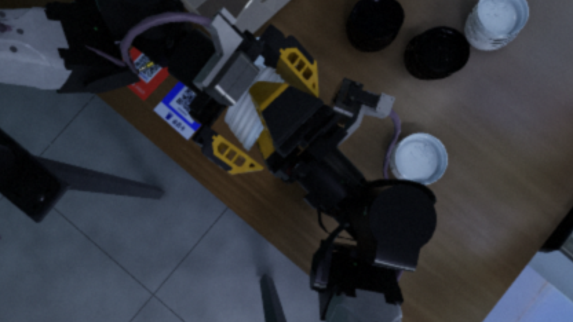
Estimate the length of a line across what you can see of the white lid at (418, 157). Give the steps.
Physical span ≈ 8.1 cm
Edges: (395, 150), (446, 165)
Span in pixels = √((446 - 395)² + (165 - 150)²) = 53 px
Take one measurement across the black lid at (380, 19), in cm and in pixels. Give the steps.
Physical span ≈ 7.8 cm
Edges: (360, 0), (393, 32)
Span in pixels = √((393 - 360)² + (32 - 0)²) = 46 px
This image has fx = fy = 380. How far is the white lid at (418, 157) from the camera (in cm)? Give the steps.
Distance from the camera = focal length · physical span / span in pixels = 380 · 8.1 / 53 = 58.1 cm
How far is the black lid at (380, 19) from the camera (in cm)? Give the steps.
Distance from the camera = focal length · physical span / span in pixels = 380 · 7.8 / 46 = 64.4 cm
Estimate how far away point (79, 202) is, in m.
1.690
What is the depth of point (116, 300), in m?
1.662
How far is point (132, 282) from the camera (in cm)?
166.9
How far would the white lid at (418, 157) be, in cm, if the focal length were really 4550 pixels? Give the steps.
Distance from the camera = focal length · physical span / span in pixels = 4550 · 8.1 / 53 = 695.4 cm
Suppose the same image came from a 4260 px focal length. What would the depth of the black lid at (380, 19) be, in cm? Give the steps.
Distance from the camera = focal length · physical span / span in pixels = 4260 · 7.8 / 46 = 722.3 cm
